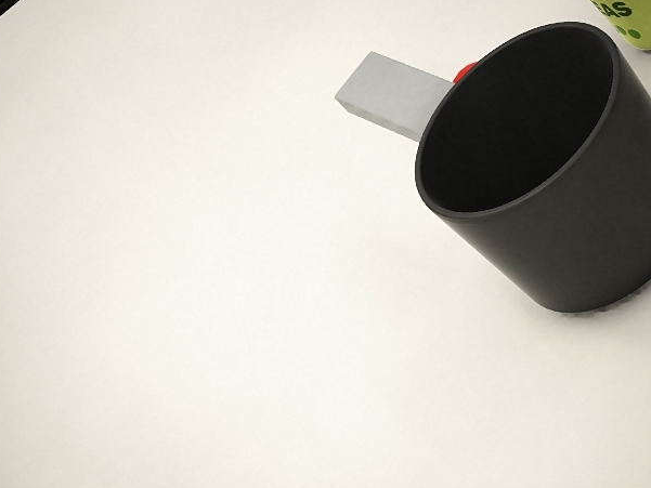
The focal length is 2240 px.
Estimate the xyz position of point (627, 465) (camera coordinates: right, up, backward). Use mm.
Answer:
(106, -78, -785)

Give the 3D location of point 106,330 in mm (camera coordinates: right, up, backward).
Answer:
(-105, -41, -1071)

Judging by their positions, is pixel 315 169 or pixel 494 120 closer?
pixel 494 120

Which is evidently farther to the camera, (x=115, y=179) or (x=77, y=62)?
(x=77, y=62)

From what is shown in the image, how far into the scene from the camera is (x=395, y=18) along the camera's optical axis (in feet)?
3.559

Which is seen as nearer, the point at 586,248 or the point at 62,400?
the point at 586,248

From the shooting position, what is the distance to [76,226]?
3.797 ft

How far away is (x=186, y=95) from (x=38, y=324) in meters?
0.148

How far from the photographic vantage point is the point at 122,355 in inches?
41.23

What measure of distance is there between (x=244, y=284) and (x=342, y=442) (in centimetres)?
14.3

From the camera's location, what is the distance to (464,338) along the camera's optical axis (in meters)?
0.890

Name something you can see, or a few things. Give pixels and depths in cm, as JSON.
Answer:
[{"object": "dark grey pot", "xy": [567, 154], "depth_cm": 90.1}]

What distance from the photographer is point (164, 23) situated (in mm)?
1244

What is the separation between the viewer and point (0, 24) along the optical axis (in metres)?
1.389

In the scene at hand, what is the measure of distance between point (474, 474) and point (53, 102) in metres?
0.512

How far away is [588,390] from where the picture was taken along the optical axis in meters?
0.823

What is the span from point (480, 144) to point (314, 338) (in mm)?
125

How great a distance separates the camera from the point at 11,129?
128.2cm
